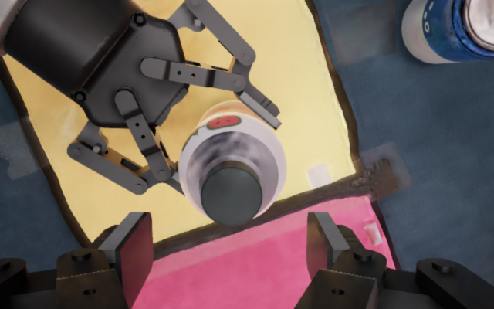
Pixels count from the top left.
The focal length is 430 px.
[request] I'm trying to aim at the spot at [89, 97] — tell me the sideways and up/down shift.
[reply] 3.7 in left and 1.7 in up to line up with the spot at [89, 97].
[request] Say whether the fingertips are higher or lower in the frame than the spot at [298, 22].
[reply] The fingertips are lower in the frame.
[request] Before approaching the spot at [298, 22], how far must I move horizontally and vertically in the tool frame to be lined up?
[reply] Aligning the claw with the spot at [298, 22] in the end effector's frame takes 2.1 in right and 4.1 in up.
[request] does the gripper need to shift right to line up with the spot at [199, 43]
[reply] no
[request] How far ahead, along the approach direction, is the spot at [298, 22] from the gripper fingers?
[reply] Roughly 10.1 in.
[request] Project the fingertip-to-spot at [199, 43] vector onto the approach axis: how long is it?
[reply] 10.0 in in the pointing direction.
